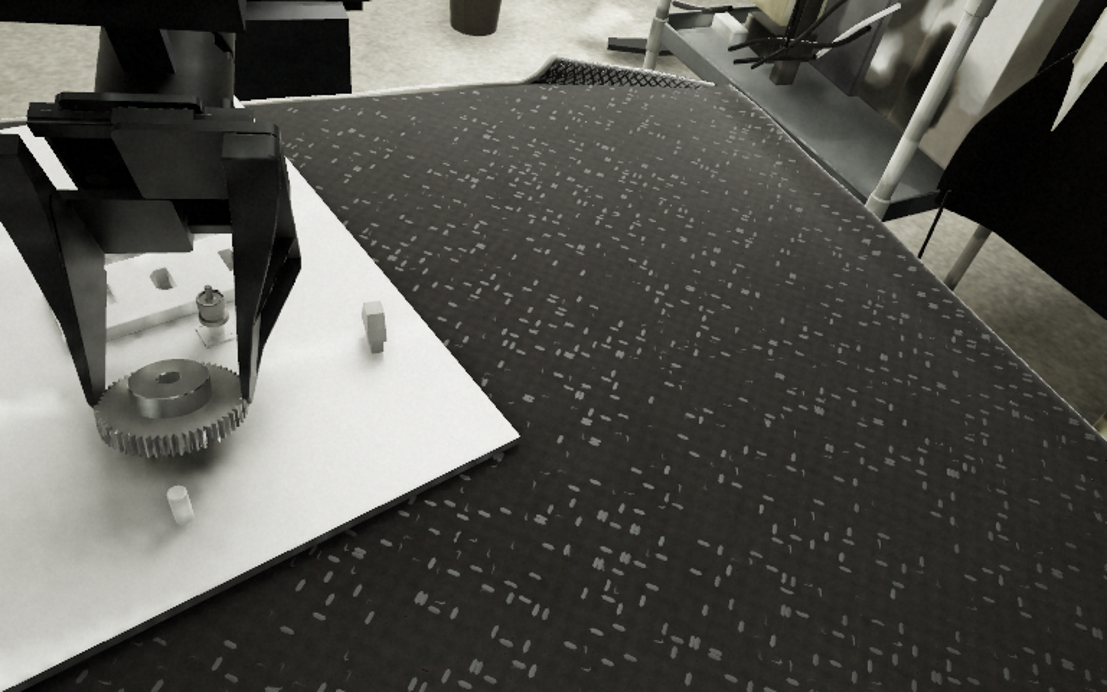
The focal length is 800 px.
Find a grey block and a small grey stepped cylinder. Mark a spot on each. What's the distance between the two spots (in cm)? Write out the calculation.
Grey block: pixel (375, 326), depth ≈ 42.3 cm
Small grey stepped cylinder: pixel (215, 306), depth ≈ 40.7 cm
Gap in the image plane ≈ 7.8 cm
Depth gap = 42.3 − 40.7 = 1.6 cm
Distance = √(gap in the image plane² + depth gap²) = √(7.8² + 1.6²) = 8.0 cm
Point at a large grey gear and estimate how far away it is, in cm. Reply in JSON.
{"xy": [127, 417], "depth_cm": 34.7}
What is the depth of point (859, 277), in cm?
55.7
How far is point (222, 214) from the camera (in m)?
0.387
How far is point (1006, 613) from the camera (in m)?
0.383
